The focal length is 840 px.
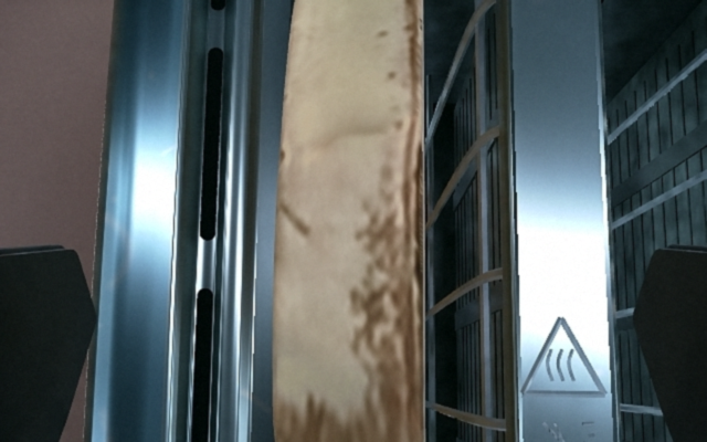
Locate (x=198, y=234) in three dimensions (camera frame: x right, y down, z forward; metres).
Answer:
(-0.026, 0.002, 0.140)

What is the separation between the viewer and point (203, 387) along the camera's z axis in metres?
0.135

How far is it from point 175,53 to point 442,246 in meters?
0.162

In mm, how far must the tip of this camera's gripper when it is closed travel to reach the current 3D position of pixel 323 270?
11

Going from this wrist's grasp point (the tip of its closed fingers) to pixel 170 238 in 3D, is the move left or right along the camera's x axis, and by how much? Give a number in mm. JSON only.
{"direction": "left", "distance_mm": 31}

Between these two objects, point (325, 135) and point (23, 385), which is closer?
point (23, 385)

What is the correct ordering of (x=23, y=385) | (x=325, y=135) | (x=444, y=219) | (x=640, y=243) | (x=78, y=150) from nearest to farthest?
(x=23, y=385), (x=325, y=135), (x=640, y=243), (x=444, y=219), (x=78, y=150)

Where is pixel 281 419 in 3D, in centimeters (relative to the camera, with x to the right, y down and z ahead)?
(-0.9, 2.4, 10.3)

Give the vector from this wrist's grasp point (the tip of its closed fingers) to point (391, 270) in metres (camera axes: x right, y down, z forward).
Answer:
(0.003, -0.001, 0.008)

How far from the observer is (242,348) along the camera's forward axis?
0.439ft

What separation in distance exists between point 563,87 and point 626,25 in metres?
0.101

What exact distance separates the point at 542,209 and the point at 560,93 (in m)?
0.020

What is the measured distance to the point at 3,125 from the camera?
0.326m

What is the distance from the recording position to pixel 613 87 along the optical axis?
0.914 feet

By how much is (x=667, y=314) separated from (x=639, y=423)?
178mm

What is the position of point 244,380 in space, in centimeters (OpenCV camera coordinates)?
(-1.7, 2.5, 13.3)

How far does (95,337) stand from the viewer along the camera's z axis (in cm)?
13.8

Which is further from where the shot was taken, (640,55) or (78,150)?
(78,150)

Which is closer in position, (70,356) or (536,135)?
(70,356)

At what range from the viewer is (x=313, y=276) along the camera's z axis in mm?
104

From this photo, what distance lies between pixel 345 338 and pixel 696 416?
0.132 feet

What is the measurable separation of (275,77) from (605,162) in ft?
0.188

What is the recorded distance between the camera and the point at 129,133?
0.142 m

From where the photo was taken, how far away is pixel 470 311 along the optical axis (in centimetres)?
23.9

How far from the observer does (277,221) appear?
0.349 ft

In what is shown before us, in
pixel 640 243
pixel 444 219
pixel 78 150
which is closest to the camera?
pixel 640 243

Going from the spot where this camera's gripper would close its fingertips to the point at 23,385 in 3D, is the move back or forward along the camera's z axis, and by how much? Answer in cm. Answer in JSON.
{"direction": "back", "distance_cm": 1.7}
